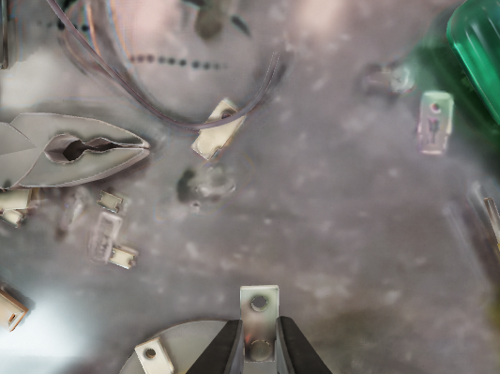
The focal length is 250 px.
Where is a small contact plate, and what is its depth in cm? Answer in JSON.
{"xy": [262, 350], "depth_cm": 8.3}
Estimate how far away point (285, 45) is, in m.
0.113
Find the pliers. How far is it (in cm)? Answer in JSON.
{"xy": [30, 147], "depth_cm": 10.5}
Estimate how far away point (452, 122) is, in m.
0.115
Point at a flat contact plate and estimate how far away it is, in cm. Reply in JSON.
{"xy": [5, 305], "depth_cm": 12.0}
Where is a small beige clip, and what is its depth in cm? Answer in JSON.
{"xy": [106, 198], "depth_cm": 11.7}
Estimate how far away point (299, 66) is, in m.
0.114
